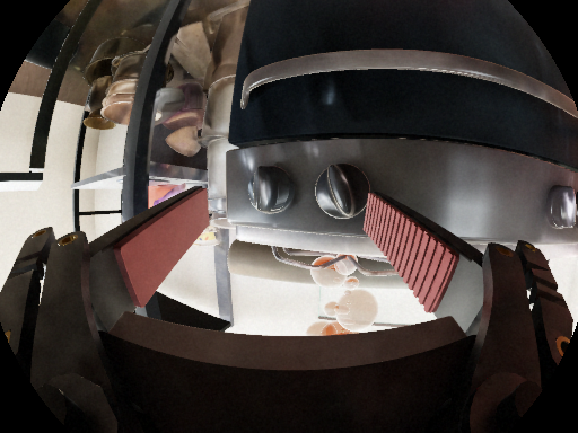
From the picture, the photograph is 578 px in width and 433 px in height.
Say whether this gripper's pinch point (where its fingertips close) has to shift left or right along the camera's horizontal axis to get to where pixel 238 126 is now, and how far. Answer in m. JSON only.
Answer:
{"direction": "left", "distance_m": 0.053}

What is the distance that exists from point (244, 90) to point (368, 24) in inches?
6.29

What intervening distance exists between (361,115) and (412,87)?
0.061 m

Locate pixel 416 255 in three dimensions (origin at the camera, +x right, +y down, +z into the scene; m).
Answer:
(0.043, 0.013, 0.063)

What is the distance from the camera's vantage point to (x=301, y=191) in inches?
7.71

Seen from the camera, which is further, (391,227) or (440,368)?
(391,227)

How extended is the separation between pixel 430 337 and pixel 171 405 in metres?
0.032

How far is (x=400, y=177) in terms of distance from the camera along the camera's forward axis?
0.519ft

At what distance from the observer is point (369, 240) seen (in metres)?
0.194

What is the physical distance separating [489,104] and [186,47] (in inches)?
34.98

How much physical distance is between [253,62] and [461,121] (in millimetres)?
230

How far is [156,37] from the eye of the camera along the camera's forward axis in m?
0.435

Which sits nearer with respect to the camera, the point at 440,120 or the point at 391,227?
the point at 391,227

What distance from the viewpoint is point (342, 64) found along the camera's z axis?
0.444 feet

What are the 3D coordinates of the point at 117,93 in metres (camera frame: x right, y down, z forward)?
(-0.545, -0.394, 0.436)

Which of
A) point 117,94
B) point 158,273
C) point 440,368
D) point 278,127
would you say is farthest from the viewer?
point 117,94

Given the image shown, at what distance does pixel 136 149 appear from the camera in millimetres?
446

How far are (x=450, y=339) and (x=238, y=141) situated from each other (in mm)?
231

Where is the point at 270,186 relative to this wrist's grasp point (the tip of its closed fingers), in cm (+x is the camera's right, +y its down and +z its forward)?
(-1.5, -1.8, 6.1)

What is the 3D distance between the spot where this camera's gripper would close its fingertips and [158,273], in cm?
8.2

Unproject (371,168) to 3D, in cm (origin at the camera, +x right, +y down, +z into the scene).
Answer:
(7.0, -4.1, 16.7)

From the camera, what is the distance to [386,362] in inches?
0.74

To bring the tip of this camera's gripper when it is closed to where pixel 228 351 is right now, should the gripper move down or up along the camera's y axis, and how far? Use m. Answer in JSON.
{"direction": "down", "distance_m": 0.025}

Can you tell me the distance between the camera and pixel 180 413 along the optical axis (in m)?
0.012

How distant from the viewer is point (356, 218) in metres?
0.178

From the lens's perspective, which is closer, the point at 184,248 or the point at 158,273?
the point at 158,273

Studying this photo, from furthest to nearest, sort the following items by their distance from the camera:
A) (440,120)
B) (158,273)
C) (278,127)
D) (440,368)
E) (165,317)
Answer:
(165,317) > (278,127) > (440,120) > (158,273) > (440,368)
